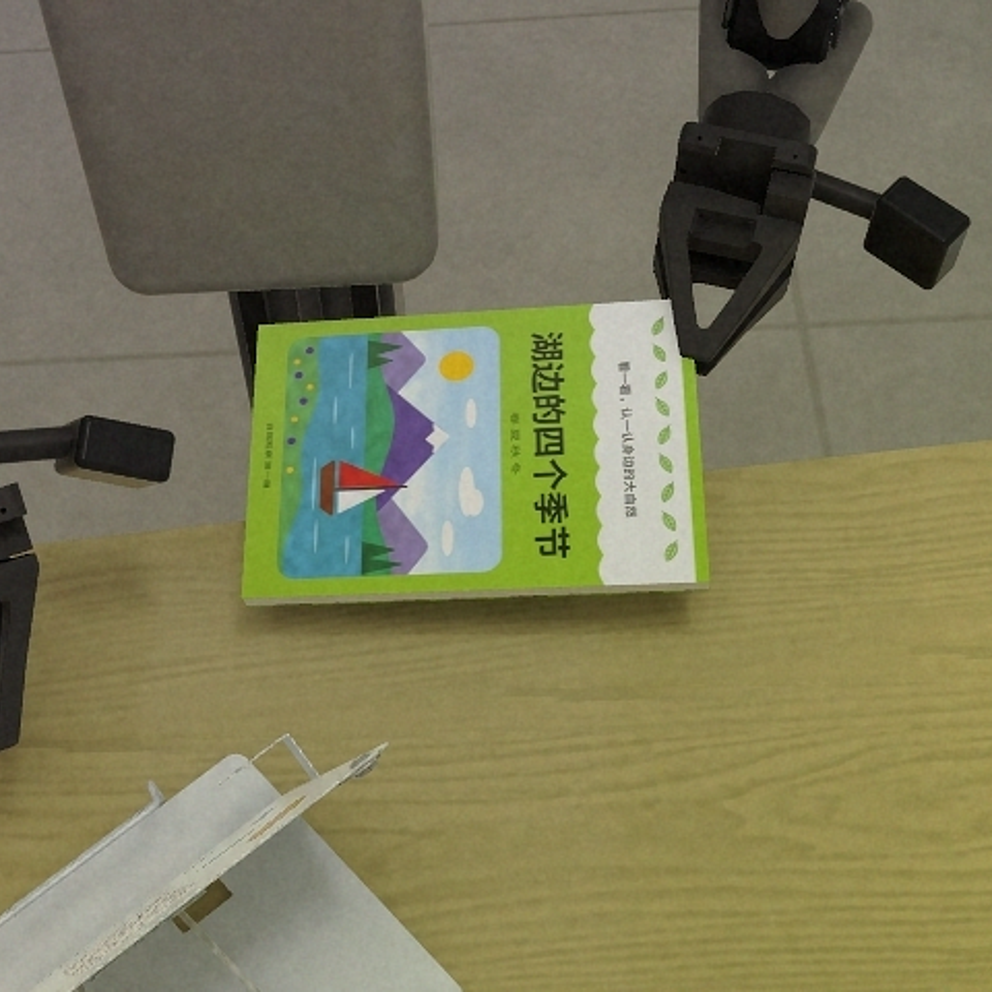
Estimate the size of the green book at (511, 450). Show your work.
True span ≈ 21.3 cm
Opposite edges: (250, 460), (700, 444)
Apparent span = √((700 - 250)² + (460 - 444)²) = 450 px
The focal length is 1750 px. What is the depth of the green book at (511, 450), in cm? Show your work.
Depth = focal length × true span / apparent span = 1750 × 21.3 / 450 = 82.8 cm
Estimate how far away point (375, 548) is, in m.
0.81
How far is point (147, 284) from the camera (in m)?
0.88
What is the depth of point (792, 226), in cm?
82.8
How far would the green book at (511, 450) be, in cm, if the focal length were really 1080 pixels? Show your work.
Depth = focal length × true span / apparent span = 1080 × 21.3 / 450 = 51.1 cm
